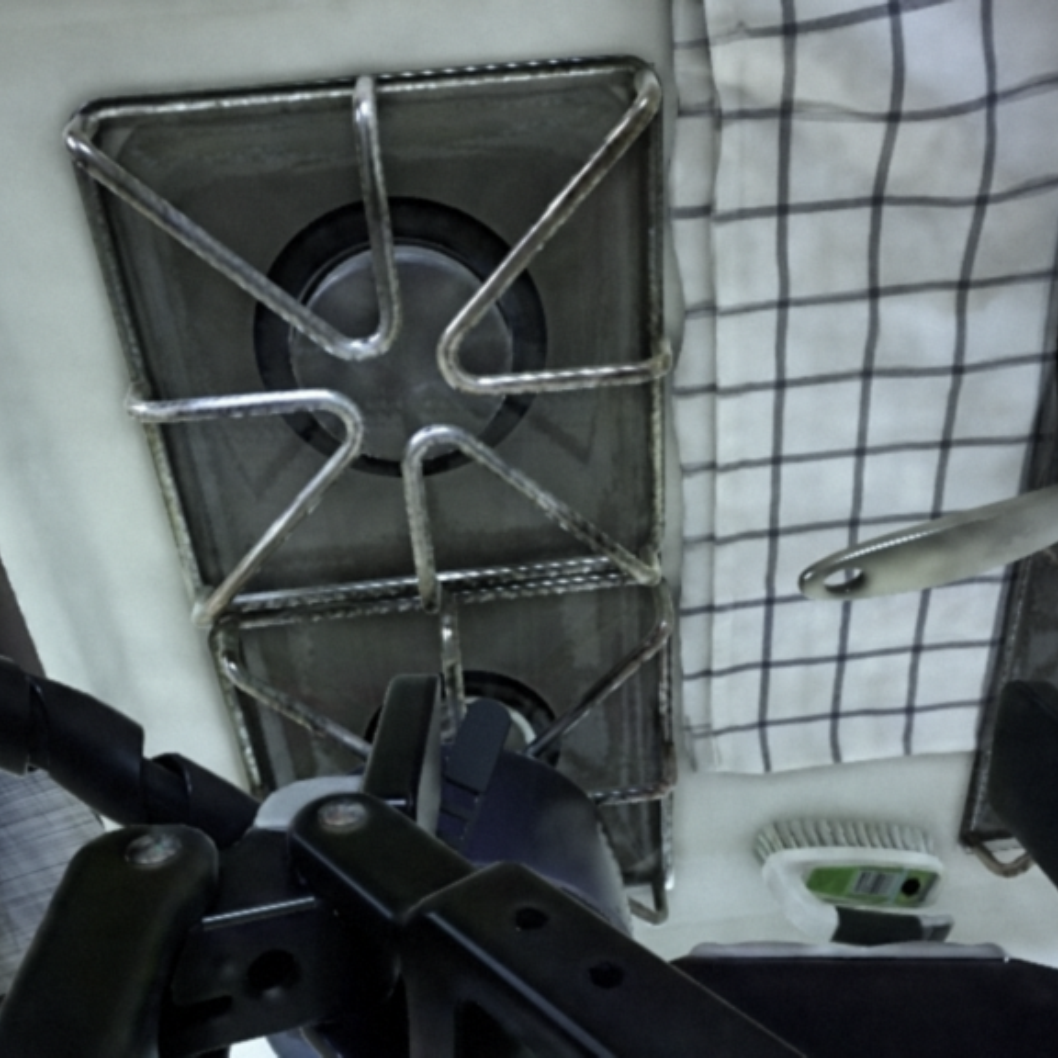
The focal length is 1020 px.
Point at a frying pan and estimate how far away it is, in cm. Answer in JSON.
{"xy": [1018, 535], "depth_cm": 35.7}
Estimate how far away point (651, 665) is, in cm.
51.5
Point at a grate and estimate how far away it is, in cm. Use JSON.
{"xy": [428, 588], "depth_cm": 43.4}
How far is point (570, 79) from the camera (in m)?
0.378
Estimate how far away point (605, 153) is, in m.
0.355
